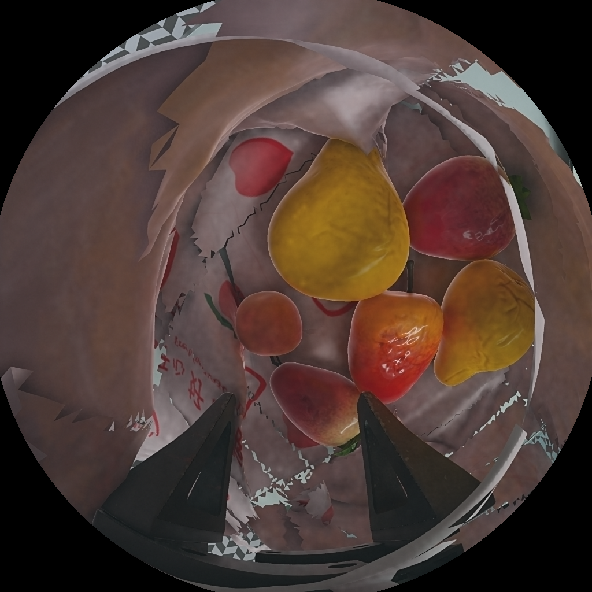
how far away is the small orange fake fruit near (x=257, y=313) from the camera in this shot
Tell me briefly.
Around 10.6 cm.
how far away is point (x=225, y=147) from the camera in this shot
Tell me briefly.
Around 10.5 cm.
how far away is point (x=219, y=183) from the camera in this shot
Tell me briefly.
Around 11.4 cm.
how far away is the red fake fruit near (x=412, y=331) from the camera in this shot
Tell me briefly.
Around 8.2 cm.
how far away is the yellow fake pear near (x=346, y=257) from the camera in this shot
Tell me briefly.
Around 7.4 cm.
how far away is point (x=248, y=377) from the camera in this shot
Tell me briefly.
Around 15.4 cm.
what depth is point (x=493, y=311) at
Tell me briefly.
Estimated at 6.2 cm.
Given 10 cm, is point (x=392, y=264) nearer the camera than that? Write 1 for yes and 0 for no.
1
